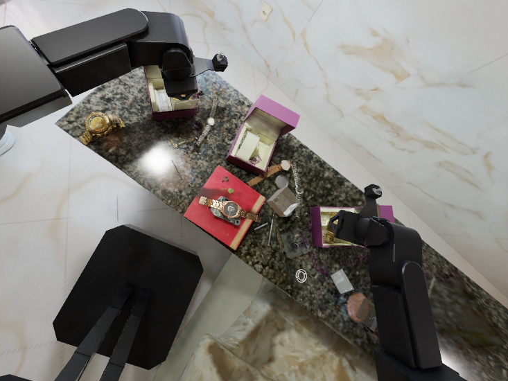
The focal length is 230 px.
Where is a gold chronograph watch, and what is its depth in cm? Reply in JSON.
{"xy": [110, 121], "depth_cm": 52.7}
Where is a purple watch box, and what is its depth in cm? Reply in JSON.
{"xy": [281, 119], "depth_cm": 54.1}
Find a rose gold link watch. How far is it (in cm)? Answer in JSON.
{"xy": [236, 212], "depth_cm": 57.3}
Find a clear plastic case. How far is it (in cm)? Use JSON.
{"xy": [285, 203], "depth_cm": 66.5}
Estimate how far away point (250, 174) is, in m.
0.657
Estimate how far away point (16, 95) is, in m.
0.258
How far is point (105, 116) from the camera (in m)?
0.518
